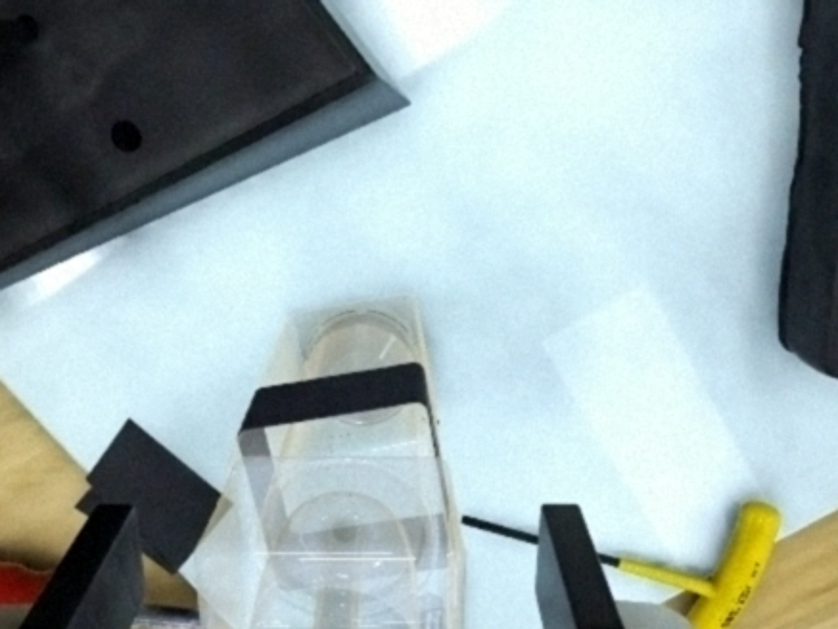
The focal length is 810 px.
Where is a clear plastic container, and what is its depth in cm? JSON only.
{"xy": [336, 440], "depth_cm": 17.5}
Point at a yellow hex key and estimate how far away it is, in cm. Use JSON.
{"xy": [723, 610], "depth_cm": 30.5}
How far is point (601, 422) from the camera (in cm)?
29.1
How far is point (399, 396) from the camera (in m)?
0.190
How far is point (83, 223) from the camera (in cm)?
23.3
